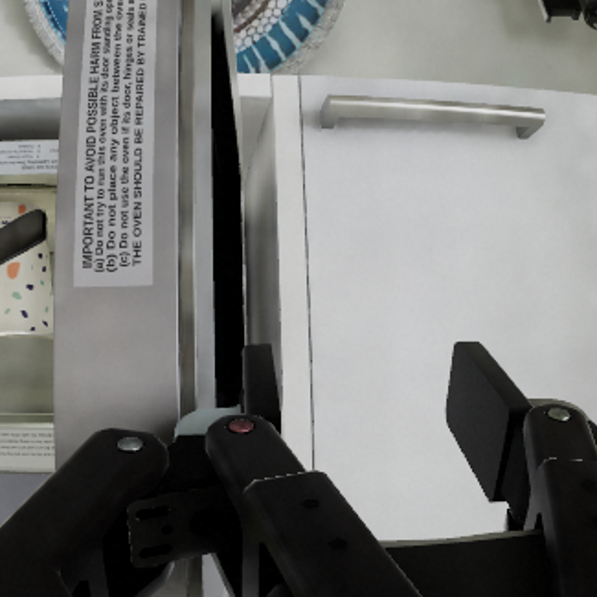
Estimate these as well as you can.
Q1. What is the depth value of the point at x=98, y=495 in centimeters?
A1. about 9.7 cm

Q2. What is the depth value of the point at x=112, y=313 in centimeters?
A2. about 13.8 cm

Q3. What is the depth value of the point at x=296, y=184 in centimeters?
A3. about 51.5 cm

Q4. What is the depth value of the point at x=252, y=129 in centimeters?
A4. about 58.9 cm

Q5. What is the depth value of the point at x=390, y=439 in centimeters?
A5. about 50.2 cm

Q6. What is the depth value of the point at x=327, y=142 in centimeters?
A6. about 52.2 cm

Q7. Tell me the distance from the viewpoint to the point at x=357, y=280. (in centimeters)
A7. about 51.3 cm

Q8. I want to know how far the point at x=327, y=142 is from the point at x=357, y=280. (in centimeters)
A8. about 10.4 cm

